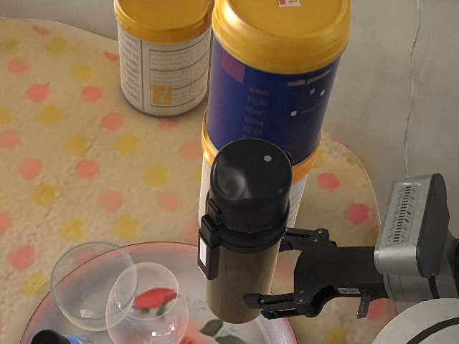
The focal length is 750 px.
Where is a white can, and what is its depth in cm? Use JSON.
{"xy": [178, 74], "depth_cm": 101.6}
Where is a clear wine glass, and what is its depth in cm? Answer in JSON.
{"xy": [140, 316], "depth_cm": 80.0}
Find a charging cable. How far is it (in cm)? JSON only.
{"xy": [406, 169], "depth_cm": 94.1}
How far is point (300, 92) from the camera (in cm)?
70.2
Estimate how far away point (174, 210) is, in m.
0.996
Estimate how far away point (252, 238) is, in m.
0.663
